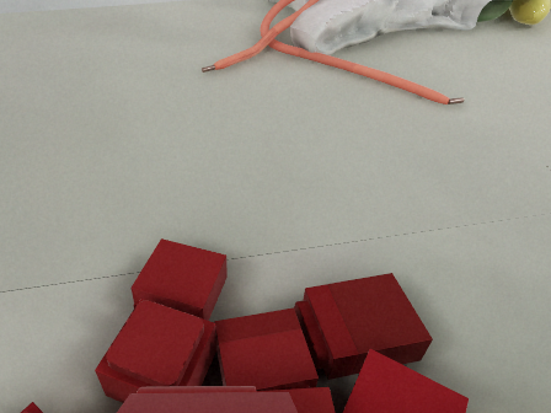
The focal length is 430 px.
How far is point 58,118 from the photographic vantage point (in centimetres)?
29.0

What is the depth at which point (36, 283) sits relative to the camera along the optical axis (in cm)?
18.9

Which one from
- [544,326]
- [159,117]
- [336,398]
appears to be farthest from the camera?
[159,117]

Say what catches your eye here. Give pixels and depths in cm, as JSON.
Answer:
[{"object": "orange cord", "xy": [330, 59], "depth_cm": 36.8}]

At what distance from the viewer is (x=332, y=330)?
166mm

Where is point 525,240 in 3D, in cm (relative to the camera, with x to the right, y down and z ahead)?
(12.3, 1.7, 23.2)

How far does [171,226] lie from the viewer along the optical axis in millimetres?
221

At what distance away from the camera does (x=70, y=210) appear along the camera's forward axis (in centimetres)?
22.4

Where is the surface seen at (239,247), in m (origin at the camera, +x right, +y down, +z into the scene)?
(-0.019, 0.020, 0.214)

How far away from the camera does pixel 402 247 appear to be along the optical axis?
22.2cm

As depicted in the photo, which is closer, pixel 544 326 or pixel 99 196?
pixel 544 326

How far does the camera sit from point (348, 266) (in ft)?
0.692

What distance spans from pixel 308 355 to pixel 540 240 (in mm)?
146

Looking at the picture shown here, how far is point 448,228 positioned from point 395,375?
0.110 m

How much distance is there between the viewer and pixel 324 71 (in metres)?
0.364

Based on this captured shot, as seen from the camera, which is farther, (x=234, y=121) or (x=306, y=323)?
(x=234, y=121)

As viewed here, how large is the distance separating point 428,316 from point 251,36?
0.319 m

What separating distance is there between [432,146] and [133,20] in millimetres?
328
